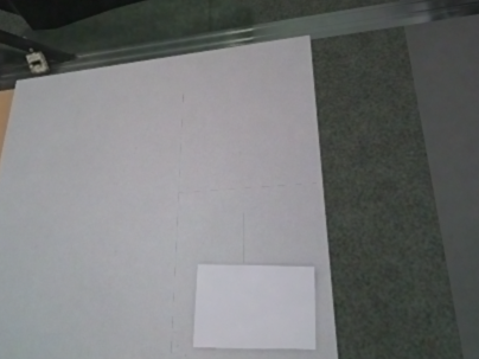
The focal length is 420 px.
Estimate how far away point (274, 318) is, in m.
0.501
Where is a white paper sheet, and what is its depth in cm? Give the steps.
Location: (255, 316)
Edge pixels: (195, 306), (315, 307)
Span in the image = √((315 - 195)² + (307 - 306)²) = 120 px
Actual span ≈ 14.5 cm
Distance from the camera = focal length · actual span / span in the image = 420 · 14.5 / 120 = 50.8 cm
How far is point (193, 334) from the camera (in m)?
0.515
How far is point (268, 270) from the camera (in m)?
0.521
